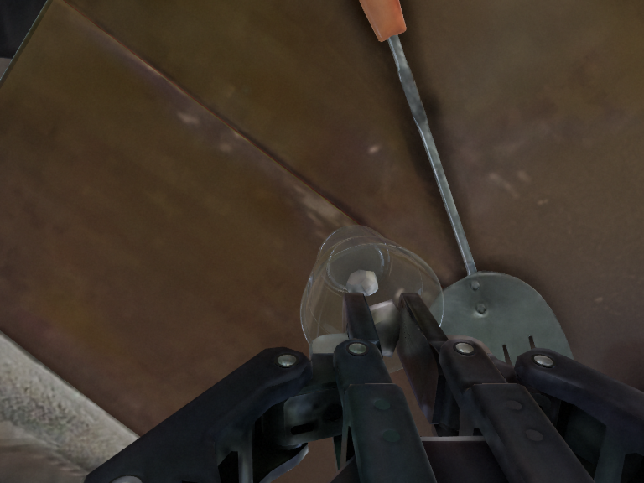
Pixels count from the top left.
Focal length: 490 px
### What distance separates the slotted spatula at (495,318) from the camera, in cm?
24.0cm.

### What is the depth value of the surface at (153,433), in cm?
Around 9.2cm.

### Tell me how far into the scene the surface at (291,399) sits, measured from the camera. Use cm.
Around 11.6cm.

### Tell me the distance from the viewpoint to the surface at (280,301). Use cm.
Around 24.7cm.

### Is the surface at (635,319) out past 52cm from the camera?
Nope.

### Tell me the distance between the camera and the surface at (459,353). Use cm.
About 12.6cm from the camera.

